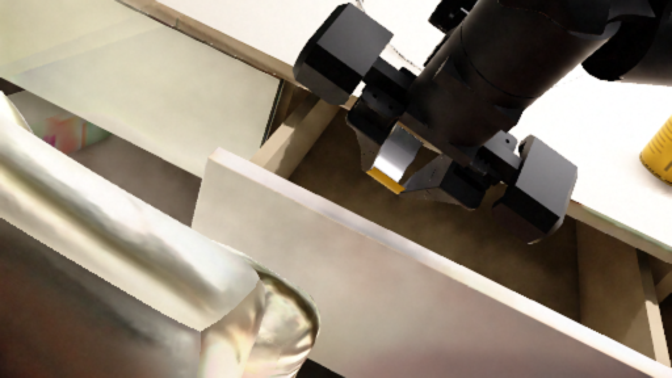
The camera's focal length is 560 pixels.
What distance is pixel [168, 227] from the camera at?
A: 8.7 centimeters B: 15.8 centimeters C: 4.7 centimeters D: 28.8 centimeters

D

What distance is pixel [651, 288] from the camera at?
A: 8.6 centimeters B: 15.3 centimeters C: 27.2 centimeters D: 48.3 centimeters

D

What distance is pixel [282, 215] from the camera at?
A: 22.8 centimeters B: 13.3 centimeters C: 39.3 centimeters

C

What distance is pixel [465, 231] from the camera at?
A: 158.4 centimeters B: 37.7 centimeters C: 60.9 centimeters D: 98.2 centimeters

C

What distance is pixel [7, 154] from the camera at?
A: 28.7 centimeters B: 17.1 centimeters

A

What distance is pixel [21, 180] from the camera at?
A: 59.1 centimeters B: 27.8 centimeters

B

What depth would a depth sensor at the camera report for pixel [120, 82]?
A: 81.3 centimeters B: 37.8 centimeters C: 119.2 centimeters D: 55.4 centimeters

D

How far is pixel [21, 180] to pixel [168, 227]?
A: 7.4 centimeters B: 13.7 centimeters

A

